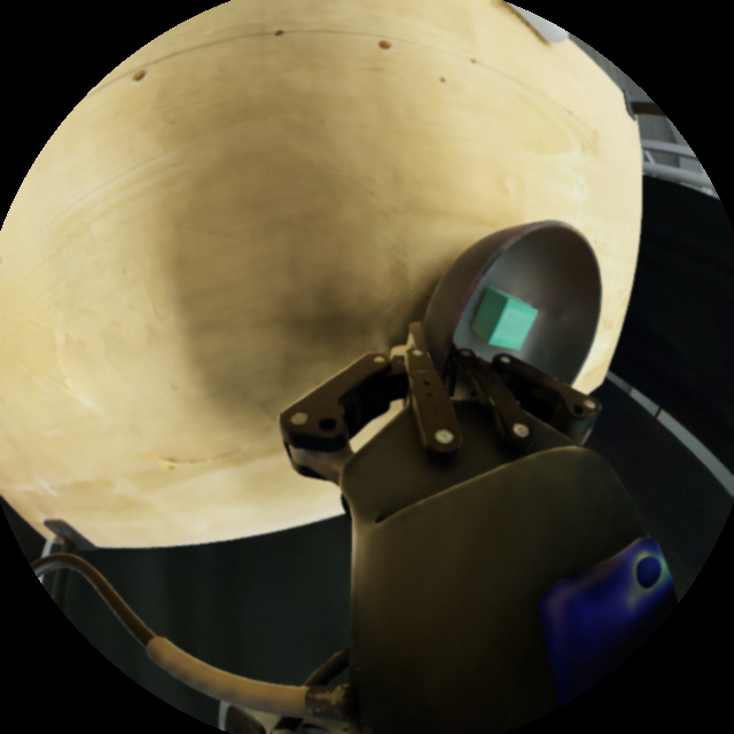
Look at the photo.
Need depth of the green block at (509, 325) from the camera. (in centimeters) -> Approx. 17.6 cm.
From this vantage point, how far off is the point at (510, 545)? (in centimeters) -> Approx. 2.8 cm.
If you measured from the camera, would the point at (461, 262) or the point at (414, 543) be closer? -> The point at (414, 543).
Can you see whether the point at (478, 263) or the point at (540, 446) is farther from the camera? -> The point at (478, 263).
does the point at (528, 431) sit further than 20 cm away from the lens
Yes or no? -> No.
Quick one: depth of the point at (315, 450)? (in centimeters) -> Approx. 8.3 cm.
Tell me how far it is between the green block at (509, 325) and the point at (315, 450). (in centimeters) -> Approx. 16.3 cm.
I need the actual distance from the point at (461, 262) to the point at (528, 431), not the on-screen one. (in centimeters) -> Approx. 9.7 cm.
